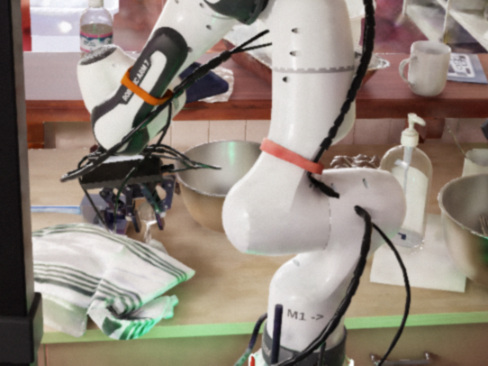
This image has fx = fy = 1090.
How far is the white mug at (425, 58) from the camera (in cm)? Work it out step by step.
Physical span ≈ 11.9 cm
Opposite edges: (418, 94), (429, 40)
Span in pixels = √((429 − 418)² + (94 − 40)²) = 55 px
Distance = focal length × physical span ÷ span in pixels = 1090 × 11.9 ÷ 55 = 235.8 cm
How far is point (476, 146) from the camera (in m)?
2.452
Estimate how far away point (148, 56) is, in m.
1.605
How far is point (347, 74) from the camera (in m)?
1.414
